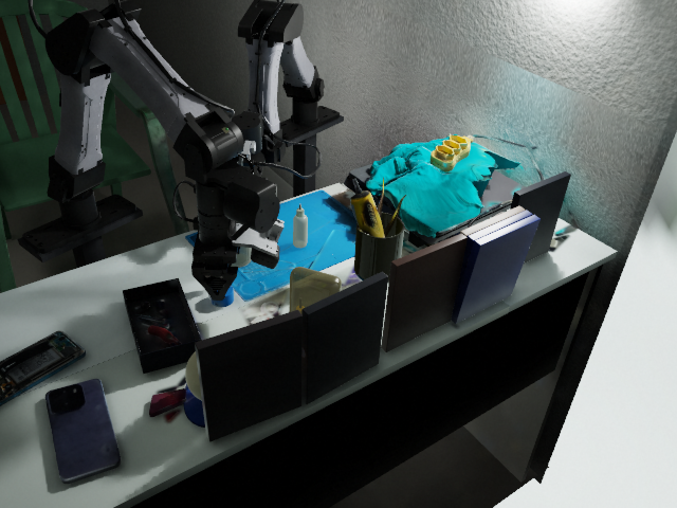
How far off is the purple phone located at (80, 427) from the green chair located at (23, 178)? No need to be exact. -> 142 cm
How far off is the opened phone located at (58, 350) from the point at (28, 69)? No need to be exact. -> 158 cm
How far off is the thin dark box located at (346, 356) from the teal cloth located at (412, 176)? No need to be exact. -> 44 cm
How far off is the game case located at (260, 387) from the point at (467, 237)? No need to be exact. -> 37 cm
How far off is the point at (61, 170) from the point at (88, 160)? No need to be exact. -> 5 cm
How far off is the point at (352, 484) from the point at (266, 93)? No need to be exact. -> 75 cm
